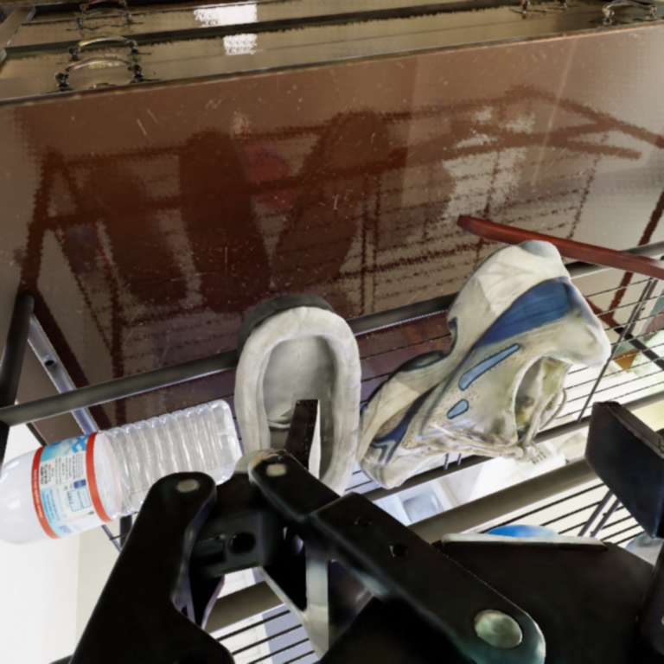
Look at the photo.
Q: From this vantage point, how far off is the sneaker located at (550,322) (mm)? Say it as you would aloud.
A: three hundred thirty-three millimetres
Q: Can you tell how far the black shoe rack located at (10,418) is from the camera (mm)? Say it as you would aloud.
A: three hundred twenty-three millimetres
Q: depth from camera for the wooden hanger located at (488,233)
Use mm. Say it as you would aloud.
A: four hundred thirty-one millimetres
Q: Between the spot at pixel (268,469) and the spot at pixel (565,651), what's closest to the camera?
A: the spot at pixel (565,651)
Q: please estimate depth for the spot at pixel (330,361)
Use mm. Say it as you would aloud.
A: three hundred sixty millimetres
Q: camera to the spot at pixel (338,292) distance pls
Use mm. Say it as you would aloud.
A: five hundred forty-nine millimetres
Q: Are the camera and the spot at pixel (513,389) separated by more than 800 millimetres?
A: nope
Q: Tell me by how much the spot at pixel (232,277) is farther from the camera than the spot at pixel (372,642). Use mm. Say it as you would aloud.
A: four hundred eighteen millimetres
